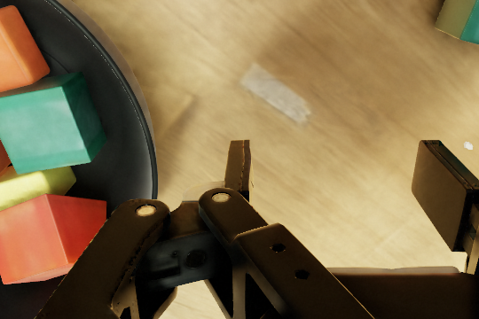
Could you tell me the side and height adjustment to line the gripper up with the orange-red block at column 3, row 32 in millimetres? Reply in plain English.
Just 135 millimeters to the left and 37 millimeters up.
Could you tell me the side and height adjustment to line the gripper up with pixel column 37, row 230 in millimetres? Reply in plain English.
Just 125 millimeters to the left and 44 millimeters down.
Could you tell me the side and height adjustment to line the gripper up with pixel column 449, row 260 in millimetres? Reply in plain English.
Just 96 millimeters to the right and 111 millimeters down.
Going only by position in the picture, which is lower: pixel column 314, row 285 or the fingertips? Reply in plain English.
In the picture, pixel column 314, row 285 appears lower than the fingertips.
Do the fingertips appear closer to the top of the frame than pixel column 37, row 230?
Yes.
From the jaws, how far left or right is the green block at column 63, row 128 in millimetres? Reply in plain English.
115 millimeters to the left, approximately.
